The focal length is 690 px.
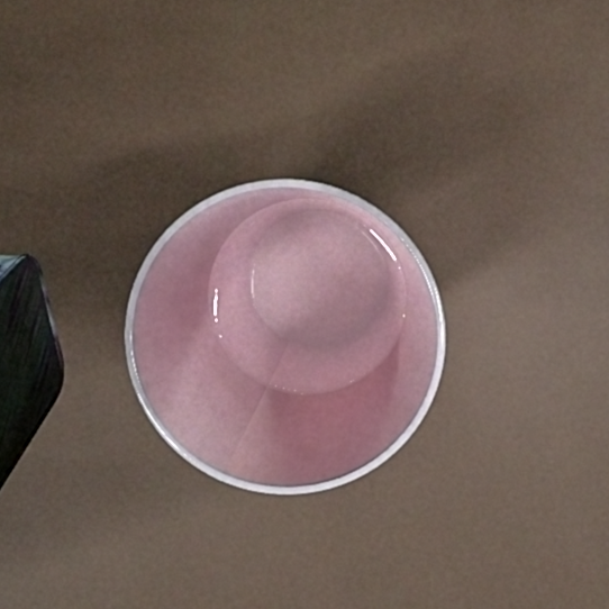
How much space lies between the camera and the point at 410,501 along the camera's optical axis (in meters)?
0.263

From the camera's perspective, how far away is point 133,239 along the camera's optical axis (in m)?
0.254

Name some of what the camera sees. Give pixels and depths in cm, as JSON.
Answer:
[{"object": "pink cup", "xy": [258, 388], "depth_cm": 21.9}]

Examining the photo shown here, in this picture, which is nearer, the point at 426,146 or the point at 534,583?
the point at 426,146

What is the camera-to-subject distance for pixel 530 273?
24.0 centimetres

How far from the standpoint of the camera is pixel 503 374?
24.9 cm

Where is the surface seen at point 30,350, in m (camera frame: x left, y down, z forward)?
(0.034, 0.005, 0.095)

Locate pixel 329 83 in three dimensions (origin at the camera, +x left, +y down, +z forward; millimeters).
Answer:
(-9, -77, 234)

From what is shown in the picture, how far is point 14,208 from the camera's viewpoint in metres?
0.257

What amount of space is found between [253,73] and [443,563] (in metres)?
0.191

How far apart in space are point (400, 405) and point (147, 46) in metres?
0.152

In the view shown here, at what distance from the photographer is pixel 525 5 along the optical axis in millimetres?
220

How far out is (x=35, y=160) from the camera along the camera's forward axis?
25.2 cm

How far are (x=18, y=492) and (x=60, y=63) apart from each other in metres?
0.156

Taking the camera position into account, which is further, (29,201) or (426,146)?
(29,201)

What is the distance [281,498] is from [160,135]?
0.455 ft

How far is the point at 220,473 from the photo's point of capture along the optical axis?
17.6cm
